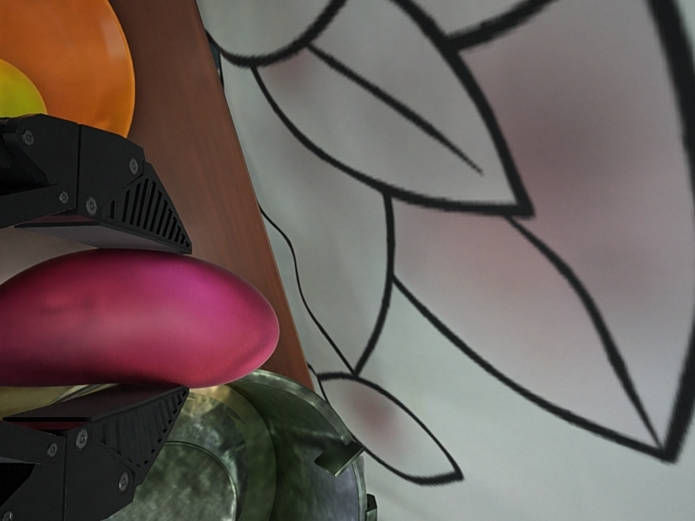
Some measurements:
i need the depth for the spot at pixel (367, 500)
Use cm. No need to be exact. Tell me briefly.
Depth: 34 centimetres.
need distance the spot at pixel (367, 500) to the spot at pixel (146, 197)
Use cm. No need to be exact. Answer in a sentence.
They're about 26 centimetres apart.
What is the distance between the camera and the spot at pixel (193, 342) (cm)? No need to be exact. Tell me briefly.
Maybe 18 centimetres.
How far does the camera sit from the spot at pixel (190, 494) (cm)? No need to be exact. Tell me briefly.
Close to 33 centimetres.
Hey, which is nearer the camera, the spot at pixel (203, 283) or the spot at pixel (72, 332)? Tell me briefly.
The spot at pixel (72, 332), I think.
